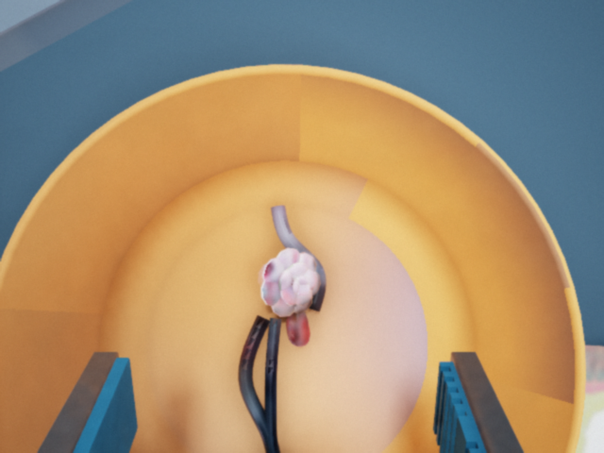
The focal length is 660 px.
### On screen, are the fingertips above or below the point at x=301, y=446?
above

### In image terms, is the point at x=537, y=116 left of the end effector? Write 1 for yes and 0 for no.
0

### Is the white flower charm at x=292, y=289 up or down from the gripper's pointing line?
down

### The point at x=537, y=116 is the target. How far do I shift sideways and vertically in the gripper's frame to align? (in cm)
right by 10.0 centimeters and up by 3.9 centimeters

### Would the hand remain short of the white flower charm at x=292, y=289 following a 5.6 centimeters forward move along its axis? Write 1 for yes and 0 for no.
1

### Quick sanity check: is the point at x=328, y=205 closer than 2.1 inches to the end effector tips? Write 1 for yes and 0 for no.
0

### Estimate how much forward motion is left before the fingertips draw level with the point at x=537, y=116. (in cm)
about 13.1 centimeters

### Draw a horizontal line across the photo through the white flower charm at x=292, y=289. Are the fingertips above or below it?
below

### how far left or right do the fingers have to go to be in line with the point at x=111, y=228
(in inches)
left by 2.4 inches

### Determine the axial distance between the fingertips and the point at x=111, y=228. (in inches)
about 3.0 inches

